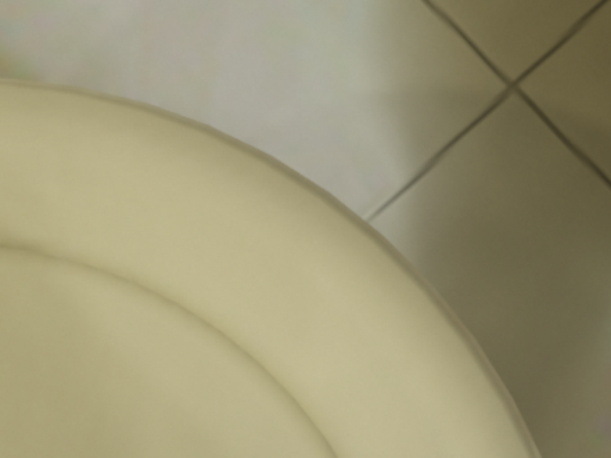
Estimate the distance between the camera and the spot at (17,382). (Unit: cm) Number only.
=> 57.7
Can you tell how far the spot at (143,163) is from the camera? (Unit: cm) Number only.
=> 59.2
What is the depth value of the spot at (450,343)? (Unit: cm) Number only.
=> 59.0
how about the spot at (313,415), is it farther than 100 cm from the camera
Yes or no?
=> no
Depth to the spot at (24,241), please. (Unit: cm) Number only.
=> 58.8
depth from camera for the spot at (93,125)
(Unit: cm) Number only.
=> 59.6
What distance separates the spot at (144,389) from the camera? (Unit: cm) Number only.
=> 57.8
